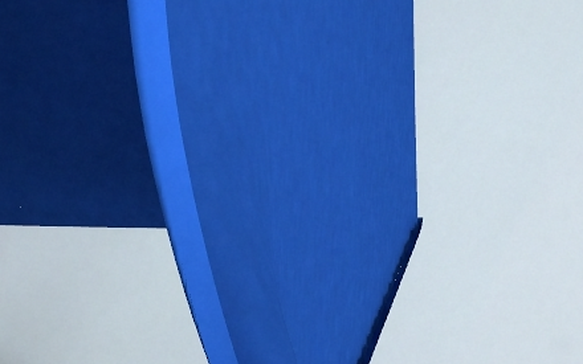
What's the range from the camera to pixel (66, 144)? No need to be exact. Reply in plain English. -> The distance from the camera to pixel (66, 144) is 26 centimetres.
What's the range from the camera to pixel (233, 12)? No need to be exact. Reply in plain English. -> The distance from the camera to pixel (233, 12) is 12 centimetres.
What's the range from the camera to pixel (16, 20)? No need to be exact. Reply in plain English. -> The distance from the camera to pixel (16, 20) is 25 centimetres.
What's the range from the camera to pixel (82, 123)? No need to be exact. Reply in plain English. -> The distance from the camera to pixel (82, 123) is 26 centimetres.
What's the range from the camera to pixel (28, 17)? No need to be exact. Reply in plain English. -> The distance from the camera to pixel (28, 17) is 25 centimetres.
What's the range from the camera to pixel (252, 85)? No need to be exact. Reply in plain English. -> The distance from the camera to pixel (252, 85) is 13 centimetres.
